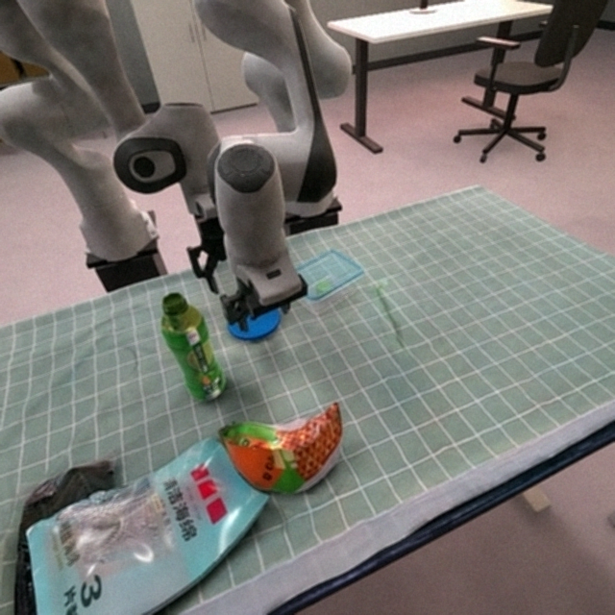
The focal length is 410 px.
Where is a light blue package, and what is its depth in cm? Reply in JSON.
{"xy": [161, 530], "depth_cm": 52.1}
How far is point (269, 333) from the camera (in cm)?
79.2
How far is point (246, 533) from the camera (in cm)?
54.0
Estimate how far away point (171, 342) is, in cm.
59.1
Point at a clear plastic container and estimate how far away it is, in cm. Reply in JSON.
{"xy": [347, 292], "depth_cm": 84.8}
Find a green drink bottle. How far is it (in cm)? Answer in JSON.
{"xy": [204, 382], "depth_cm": 66.2}
